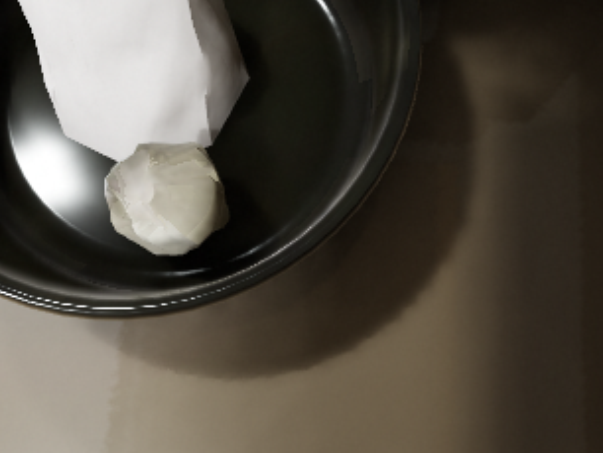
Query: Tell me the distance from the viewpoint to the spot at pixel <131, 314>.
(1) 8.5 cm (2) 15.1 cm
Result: 2
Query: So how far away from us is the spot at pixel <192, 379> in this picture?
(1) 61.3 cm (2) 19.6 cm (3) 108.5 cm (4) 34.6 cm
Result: 2
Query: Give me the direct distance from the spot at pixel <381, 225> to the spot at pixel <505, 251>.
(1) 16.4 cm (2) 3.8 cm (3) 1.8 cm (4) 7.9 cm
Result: 2
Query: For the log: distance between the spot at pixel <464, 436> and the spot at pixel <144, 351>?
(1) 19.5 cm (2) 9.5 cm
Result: 2
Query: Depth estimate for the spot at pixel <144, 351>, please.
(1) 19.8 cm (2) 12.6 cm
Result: 1
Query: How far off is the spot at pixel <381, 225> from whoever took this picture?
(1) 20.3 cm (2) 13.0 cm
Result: 1
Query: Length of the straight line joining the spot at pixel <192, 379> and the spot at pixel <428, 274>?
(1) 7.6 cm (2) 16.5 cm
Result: 1
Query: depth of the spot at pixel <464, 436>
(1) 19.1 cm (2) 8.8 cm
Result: 1
